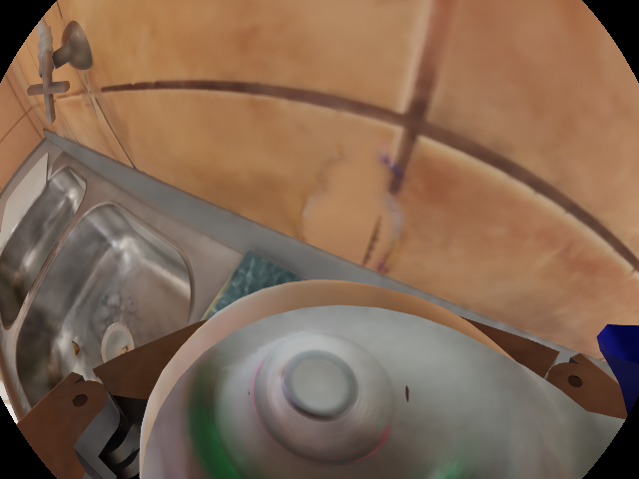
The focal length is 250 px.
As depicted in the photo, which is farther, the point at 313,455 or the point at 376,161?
the point at 376,161

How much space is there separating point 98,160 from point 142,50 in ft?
1.350

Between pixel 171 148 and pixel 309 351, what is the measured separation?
0.220 m

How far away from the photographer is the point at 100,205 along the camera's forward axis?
13.09 inches

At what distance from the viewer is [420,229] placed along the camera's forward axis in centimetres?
13.9

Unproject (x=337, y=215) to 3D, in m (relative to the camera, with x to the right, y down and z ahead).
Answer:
(0.013, -0.017, 0.167)

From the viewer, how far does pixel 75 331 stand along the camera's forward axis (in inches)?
12.00

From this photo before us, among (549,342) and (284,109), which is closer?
(284,109)

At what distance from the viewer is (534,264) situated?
4.32 inches

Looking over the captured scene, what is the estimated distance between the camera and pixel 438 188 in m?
0.109

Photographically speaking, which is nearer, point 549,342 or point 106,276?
point 549,342

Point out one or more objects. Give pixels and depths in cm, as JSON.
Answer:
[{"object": "steel sink basin", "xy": [57, 198], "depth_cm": 44.9}]

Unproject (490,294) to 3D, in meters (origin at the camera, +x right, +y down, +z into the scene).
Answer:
(0.133, 0.043, 0.155)

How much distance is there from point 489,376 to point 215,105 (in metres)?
0.172

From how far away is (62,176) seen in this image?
0.432m

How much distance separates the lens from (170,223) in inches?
12.09

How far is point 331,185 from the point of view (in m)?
0.145

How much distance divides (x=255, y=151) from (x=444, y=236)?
0.130m
